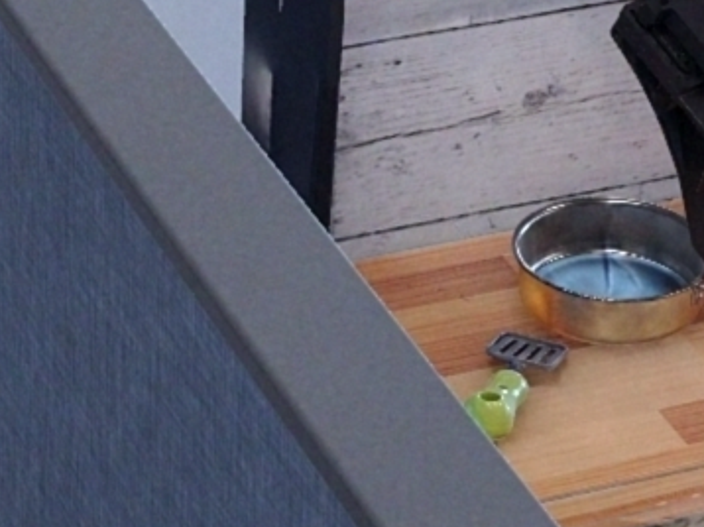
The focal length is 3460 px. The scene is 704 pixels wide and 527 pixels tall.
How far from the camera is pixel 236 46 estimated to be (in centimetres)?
230.4

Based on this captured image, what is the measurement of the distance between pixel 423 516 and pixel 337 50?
1.653 feet

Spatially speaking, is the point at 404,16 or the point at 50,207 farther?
the point at 404,16

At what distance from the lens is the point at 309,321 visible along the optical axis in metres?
1.217

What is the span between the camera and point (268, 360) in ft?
3.919

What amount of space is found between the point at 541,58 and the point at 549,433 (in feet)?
0.686

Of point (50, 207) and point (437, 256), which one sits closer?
point (50, 207)

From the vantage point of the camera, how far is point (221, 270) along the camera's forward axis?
4.082ft

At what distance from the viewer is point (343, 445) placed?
1152mm

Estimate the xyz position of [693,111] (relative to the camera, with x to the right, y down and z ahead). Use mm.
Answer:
(154, -69, 1555)

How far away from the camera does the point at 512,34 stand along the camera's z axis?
168.1cm

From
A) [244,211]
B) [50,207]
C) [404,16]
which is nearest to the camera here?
[244,211]

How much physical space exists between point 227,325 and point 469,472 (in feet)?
0.410

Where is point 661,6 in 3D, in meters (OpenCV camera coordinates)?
(0.139, -0.115, 1.552)

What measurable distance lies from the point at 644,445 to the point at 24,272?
0.302m

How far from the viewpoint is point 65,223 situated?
1.402 m

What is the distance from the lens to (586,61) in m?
1.707
